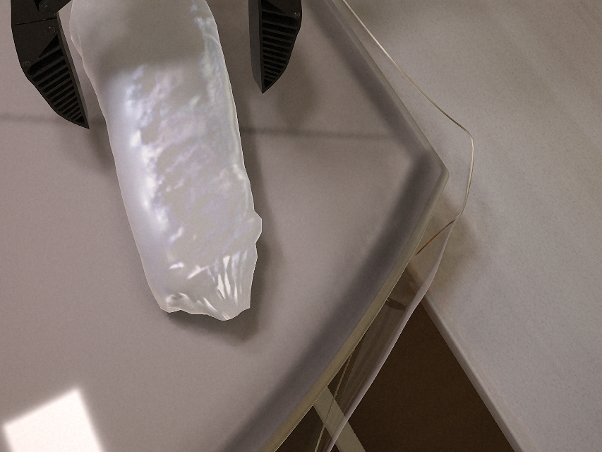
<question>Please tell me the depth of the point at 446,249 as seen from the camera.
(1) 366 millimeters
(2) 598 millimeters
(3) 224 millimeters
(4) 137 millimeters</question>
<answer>2</answer>
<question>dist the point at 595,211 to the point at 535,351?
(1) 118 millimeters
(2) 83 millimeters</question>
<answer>1</answer>
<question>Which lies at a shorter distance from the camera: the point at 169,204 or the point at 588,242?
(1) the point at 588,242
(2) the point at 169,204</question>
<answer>2</answer>
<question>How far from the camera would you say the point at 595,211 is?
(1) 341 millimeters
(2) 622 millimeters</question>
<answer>2</answer>
